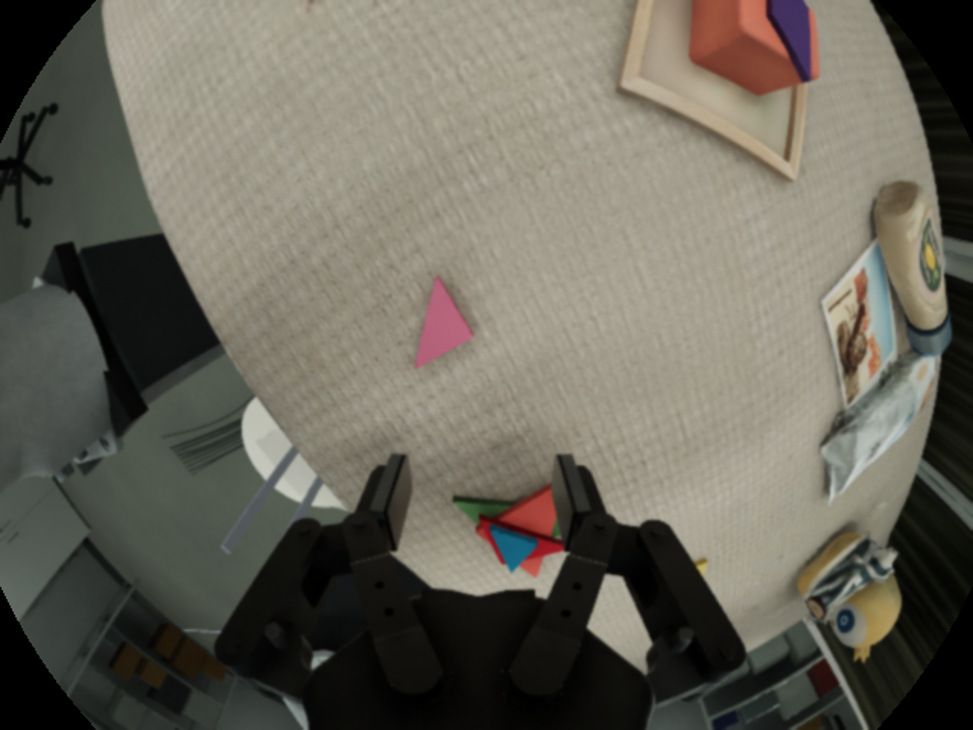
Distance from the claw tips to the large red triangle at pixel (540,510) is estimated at 88 mm.
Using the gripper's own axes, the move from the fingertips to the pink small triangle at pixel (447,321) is 17 mm left, 52 mm up and 52 mm forward.
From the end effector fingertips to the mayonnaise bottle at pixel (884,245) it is 324 mm.
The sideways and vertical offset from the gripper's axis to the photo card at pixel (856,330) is 290 mm right and 56 mm up.
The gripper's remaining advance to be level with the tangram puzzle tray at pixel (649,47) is 56 mm.
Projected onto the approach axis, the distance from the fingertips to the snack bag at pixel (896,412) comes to 20 mm.
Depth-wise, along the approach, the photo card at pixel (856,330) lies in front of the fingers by 55 mm.
